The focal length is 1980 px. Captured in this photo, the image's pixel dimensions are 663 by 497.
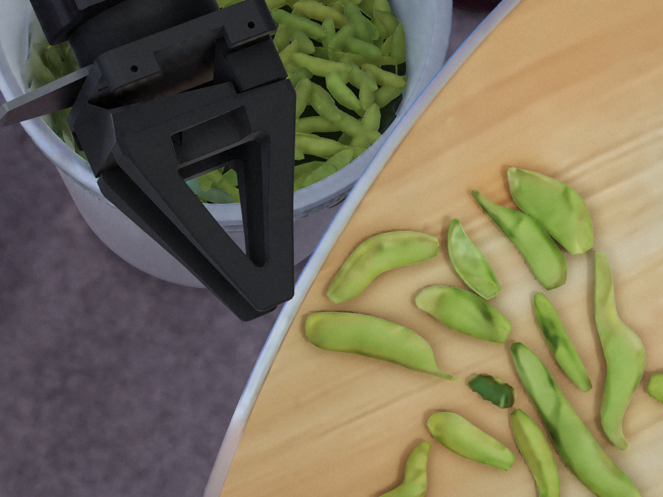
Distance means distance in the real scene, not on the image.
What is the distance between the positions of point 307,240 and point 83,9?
814mm

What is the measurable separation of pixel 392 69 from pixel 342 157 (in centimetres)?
9.1

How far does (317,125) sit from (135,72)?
0.667 meters

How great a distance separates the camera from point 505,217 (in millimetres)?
849

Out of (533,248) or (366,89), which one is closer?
(533,248)

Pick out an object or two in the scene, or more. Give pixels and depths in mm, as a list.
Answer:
- green bean pod [632,363]: 836 mm
- bent green pod [423,246]: 842 mm

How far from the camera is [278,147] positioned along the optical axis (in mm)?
714

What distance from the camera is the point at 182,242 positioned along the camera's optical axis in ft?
2.442

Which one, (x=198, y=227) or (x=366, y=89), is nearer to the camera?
(x=198, y=227)

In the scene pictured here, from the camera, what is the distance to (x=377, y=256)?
0.839 m

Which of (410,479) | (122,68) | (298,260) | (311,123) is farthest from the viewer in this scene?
(298,260)

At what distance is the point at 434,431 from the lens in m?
0.827

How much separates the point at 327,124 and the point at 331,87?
0.037 meters

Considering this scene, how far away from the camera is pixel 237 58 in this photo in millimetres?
710

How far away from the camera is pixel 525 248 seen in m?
0.847

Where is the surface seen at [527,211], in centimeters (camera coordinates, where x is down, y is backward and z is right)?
(-1.6, -85.0, 8.4)

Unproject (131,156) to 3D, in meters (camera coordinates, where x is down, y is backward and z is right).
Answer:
(-0.032, -0.695, -0.070)

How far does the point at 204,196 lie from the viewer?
1331 mm
